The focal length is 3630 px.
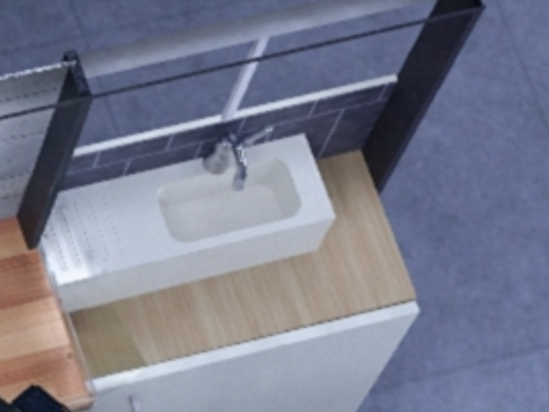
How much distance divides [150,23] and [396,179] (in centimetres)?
40.4

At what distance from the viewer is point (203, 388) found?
14.524 feet

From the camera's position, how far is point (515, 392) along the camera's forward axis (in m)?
4.917

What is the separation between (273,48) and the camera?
5.060 meters

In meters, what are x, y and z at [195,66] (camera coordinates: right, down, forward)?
(-0.109, -0.193, 5.023)

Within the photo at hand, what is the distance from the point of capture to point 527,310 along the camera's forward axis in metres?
4.973

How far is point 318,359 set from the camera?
14.682 feet

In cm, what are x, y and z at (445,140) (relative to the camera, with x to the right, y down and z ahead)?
(23.8, -9.1, 505.6)

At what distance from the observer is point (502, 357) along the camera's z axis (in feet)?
16.191

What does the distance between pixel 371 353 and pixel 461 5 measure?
1.973 feet

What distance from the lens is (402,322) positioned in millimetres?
4453

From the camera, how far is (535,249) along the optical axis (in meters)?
5.015

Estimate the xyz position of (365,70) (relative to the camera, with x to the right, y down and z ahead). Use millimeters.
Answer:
(127, -189, 5076)

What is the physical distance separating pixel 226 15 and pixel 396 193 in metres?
0.348

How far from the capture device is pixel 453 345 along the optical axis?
4.927 meters

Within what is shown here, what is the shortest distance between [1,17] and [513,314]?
81.2 centimetres
